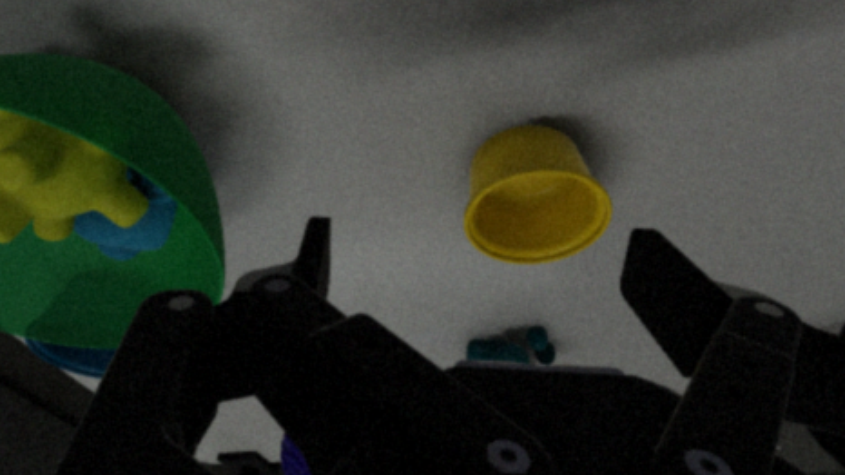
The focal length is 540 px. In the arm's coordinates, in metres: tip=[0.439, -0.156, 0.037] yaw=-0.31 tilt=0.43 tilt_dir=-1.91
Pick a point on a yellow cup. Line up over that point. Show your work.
Yellow cup: at (537, 223)
Where the gripper would land: (451, 68)
Gap right in the picture ≈ 0.053 m
Gap up in the picture ≈ -0.078 m
Picture right, in the arm's axes = (cos(yaw), sin(yaw)) = (cos(-0.31), sin(-0.31)) = (0.952, -0.305)
Picture up, in the arm's axes = (-sin(yaw), cos(yaw)) = (0.305, 0.952)
Move = gap right × picture right + gap up × picture up = 0.053 × (0.952, -0.305) + (-0.078) × (0.305, 0.952) = (0.027, -0.090) m
Goal = tip + move = (0.439, -0.156) + (0.027, -0.090) = (0.466, -0.246) m
Length of the move = √(0.027² + (-0.090)²) = 0.094 m
Lined up before moving (within 0.02 m)? 0.094 ≥ 0.02, so no
